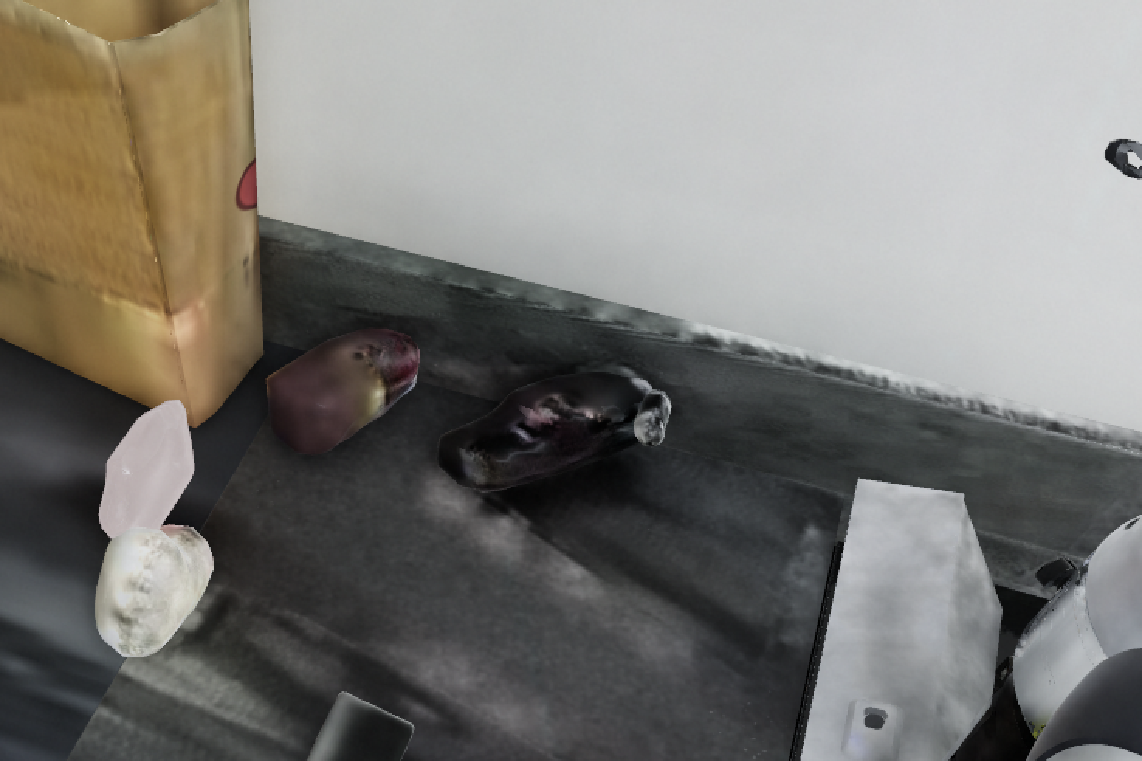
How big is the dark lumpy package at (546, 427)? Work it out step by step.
Physical size ≈ 15.6 cm
Opposite edges: (437, 460), (664, 393)
Apparent size = √((664 - 437)² + (460 - 393)²) = 237 px
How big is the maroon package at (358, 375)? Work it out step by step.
Physical size ≈ 11.2 cm
Opposite edges: (272, 429), (413, 341)
Apparent size = √((413 - 272)² + (429 - 341)²) = 166 px
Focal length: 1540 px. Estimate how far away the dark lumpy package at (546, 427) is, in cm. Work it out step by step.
Depth = focal length · physical size / apparent size = 1540 · 15.6 / 237 = 101.4 cm
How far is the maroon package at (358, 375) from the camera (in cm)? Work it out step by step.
Depth = focal length · physical size / apparent size = 1540 · 11.2 / 166 = 103.9 cm
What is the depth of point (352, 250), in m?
1.03
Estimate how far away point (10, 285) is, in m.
1.07
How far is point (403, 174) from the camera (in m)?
0.99
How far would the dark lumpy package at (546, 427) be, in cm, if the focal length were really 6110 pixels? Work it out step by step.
Depth = focal length · physical size / apparent size = 6110 · 15.6 / 237 = 402.2 cm
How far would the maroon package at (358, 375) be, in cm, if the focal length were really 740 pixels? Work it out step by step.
Depth = focal length · physical size / apparent size = 740 · 11.2 / 166 = 49.9 cm
